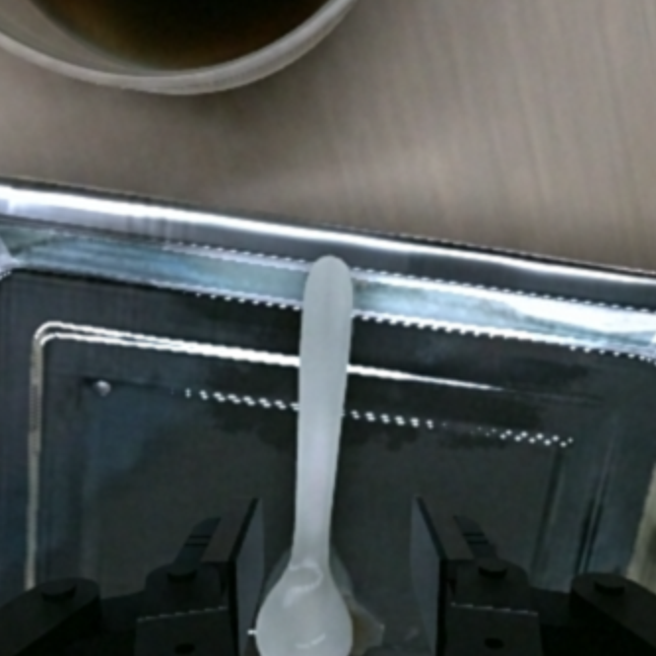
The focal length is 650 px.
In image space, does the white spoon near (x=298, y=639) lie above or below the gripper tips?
below
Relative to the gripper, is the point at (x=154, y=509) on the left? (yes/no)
yes
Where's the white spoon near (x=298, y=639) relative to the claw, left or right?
left
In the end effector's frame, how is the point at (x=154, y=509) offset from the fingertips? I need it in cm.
left 5.9 centimetres; down 1.4 centimetres; forward 6.0 centimetres
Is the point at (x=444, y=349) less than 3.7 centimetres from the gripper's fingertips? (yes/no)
no
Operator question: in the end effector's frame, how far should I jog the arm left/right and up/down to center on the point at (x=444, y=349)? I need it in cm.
right 3.4 centimetres; up 3.8 centimetres
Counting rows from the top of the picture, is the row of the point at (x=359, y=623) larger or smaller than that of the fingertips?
larger
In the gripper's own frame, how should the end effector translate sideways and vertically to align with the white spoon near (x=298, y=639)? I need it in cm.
left 1.3 centimetres; down 5.1 centimetres
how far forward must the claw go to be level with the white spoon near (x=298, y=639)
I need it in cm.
4.2 centimetres
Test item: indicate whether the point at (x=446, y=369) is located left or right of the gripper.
right
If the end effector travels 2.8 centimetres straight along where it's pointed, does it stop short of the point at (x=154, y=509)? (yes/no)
yes
